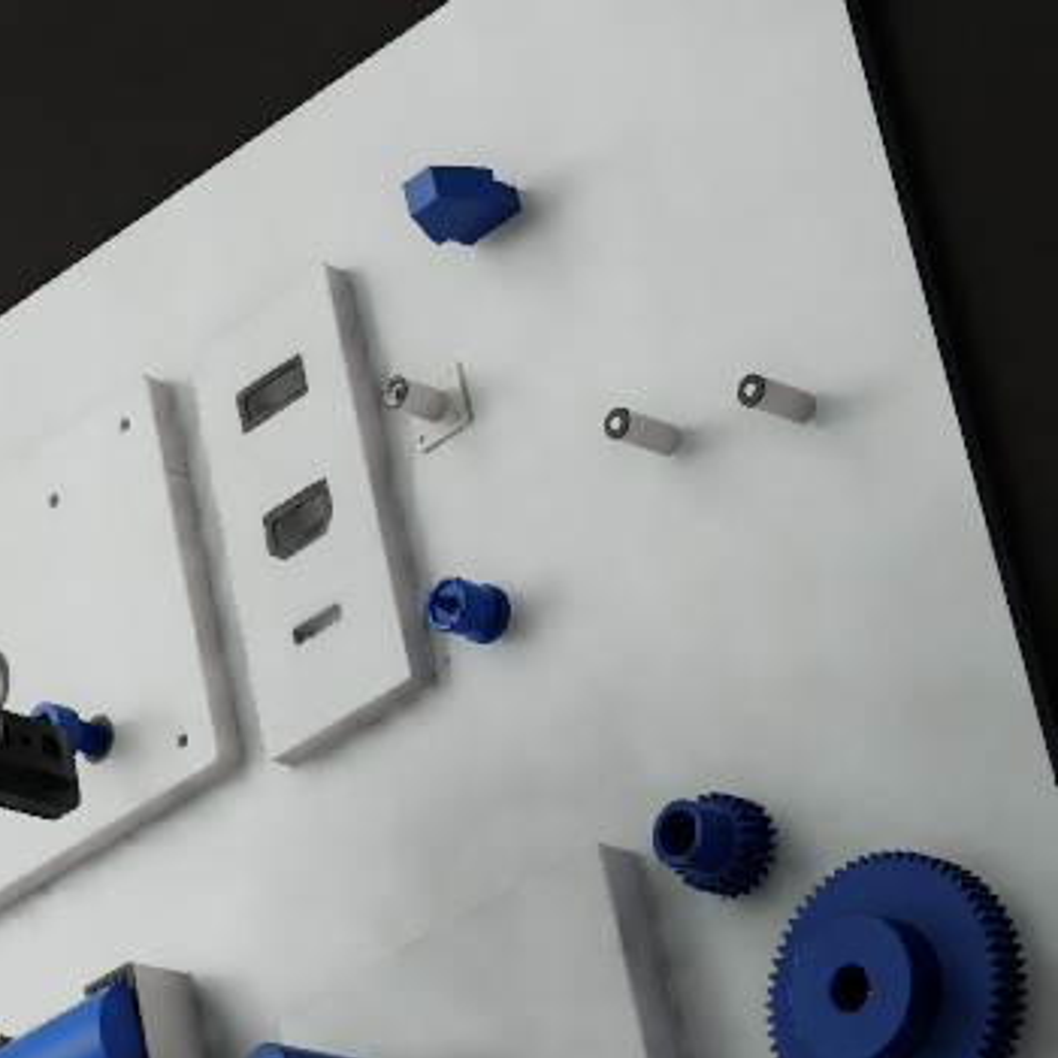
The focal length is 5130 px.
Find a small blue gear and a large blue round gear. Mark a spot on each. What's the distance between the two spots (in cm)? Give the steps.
Small blue gear: pixel (714, 835), depth ≈ 112.8 cm
Large blue round gear: pixel (899, 1005), depth ≈ 107.7 cm
Gap across the image ≈ 4.6 cm
Depth gap = 112.8 − 107.7 = 5.1 cm
Distance = √(gap across the image² + depth gap²) = √(4.6² + 5.1²) = 6.9 cm
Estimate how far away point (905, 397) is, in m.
1.137
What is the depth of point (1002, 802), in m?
1.094
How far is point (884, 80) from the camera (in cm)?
116.9
